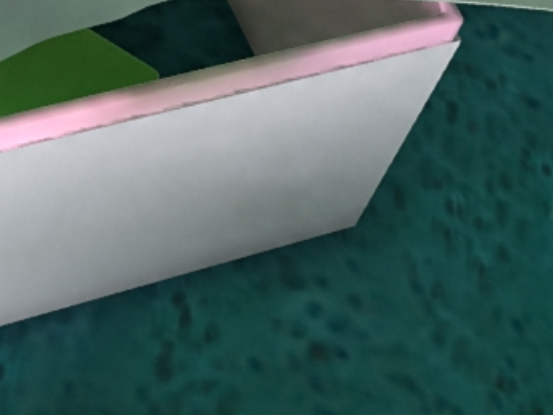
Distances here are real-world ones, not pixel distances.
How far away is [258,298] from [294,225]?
0.019 m

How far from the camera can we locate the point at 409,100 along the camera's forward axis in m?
0.356

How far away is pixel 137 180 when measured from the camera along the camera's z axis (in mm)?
335

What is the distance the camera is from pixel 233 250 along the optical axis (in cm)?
38.7

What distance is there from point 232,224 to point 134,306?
3.0 cm

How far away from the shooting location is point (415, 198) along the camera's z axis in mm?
413

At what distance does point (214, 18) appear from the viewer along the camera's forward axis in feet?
1.398

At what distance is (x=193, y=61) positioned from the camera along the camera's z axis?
418 millimetres

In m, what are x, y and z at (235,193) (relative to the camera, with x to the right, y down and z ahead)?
(-0.009, -0.003, 0.360)

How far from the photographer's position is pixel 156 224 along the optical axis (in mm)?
357

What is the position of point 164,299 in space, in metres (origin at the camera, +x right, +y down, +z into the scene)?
(-0.025, 0.021, 0.382)

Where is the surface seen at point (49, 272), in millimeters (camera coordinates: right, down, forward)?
(-48, 14, 356)

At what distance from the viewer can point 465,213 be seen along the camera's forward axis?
1.361 ft

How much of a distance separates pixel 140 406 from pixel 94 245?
3.9cm

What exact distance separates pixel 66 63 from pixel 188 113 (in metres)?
0.066

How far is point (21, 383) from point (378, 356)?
8.2 centimetres

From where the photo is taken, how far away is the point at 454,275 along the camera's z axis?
40.5 cm
